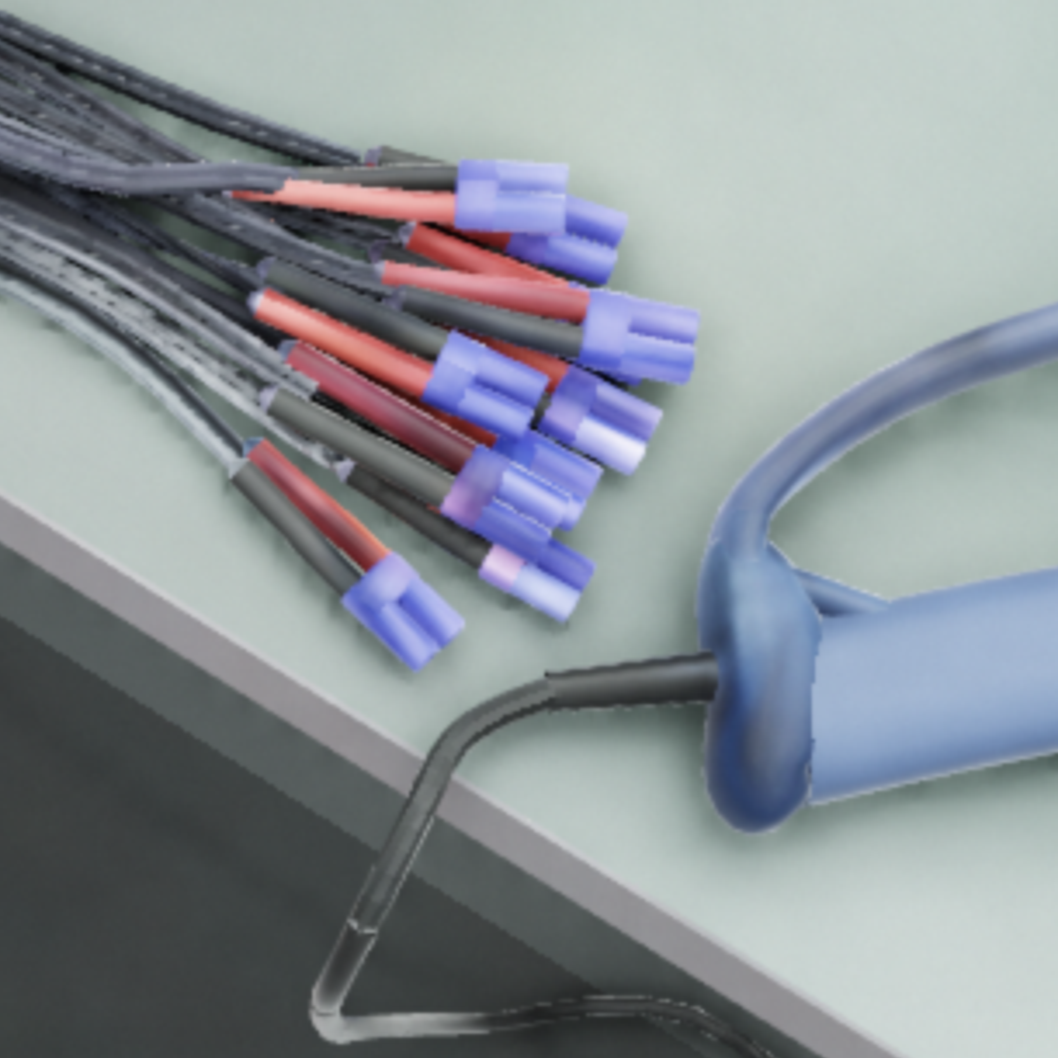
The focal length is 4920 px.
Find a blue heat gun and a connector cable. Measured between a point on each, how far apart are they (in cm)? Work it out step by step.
Blue heat gun: at (945, 698), depth ≈ 106.1 cm
Connector cable: at (542, 206), depth ≈ 109.8 cm
Gap in the image plane ≈ 13.8 cm
Depth gap = 109.8 - 106.1 = 3.7 cm
Distance = sqrt(gap in the image plane^2 + depth gap^2) = sqrt(13.8^2 + 3.7^2) = 14.3 cm
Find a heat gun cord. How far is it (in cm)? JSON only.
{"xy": [435, 789], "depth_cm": 106.1}
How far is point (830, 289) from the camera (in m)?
1.13
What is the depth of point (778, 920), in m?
1.08
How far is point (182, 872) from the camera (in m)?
1.85
